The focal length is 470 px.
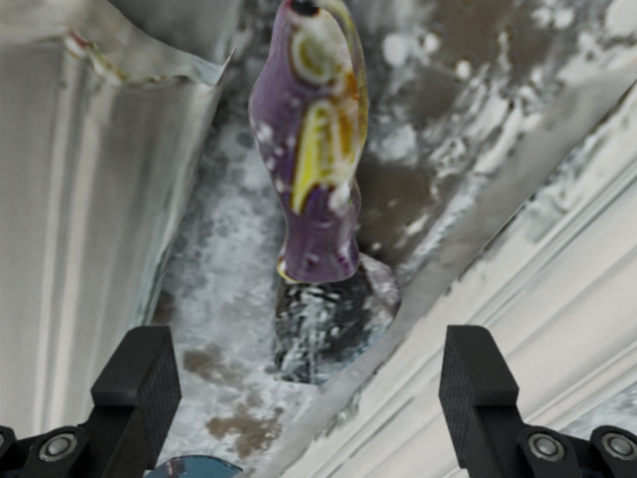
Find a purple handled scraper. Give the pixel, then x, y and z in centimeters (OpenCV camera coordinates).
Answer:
(329, 305), at (0.5, 2.7, 19.5)

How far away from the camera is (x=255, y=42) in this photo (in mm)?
139

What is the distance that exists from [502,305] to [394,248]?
0.052 meters

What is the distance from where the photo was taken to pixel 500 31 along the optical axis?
0.137m

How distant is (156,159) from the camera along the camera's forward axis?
5.95 inches

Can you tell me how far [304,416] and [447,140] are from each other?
18.4 centimetres

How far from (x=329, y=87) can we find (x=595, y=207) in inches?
4.14

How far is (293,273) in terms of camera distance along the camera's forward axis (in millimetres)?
169

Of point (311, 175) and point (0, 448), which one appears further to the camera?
point (311, 175)

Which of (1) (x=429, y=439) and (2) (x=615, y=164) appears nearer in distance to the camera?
(2) (x=615, y=164)

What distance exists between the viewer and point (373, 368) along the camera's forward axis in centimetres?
24.1

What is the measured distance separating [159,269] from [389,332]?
0.352 feet

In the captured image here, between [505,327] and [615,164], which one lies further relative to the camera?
[505,327]

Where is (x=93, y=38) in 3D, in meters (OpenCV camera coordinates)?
(-0.059, -0.053, 0.125)

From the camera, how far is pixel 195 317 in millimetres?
218

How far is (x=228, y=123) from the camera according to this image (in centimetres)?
15.6

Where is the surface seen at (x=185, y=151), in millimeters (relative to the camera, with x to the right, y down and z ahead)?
(-42, -27, 150)

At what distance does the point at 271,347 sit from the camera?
231mm
